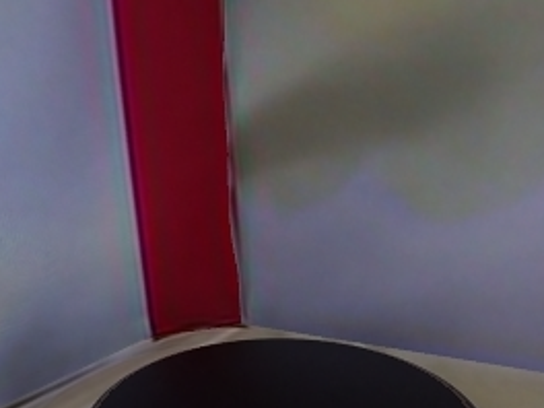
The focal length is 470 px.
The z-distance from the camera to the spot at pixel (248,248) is 21.4 centimetres.
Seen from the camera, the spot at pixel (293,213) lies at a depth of 19.9 centimetres.
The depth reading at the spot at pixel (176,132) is 19.6 centimetres.
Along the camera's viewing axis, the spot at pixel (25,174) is 13.4 centimetres out.
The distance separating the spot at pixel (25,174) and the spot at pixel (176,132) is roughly 7.3 centimetres.
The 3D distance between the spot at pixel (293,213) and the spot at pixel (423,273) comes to 5.3 centimetres.
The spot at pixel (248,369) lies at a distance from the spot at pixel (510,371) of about 8.6 centimetres.
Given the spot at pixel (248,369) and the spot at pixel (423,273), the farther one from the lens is the spot at pixel (423,273).
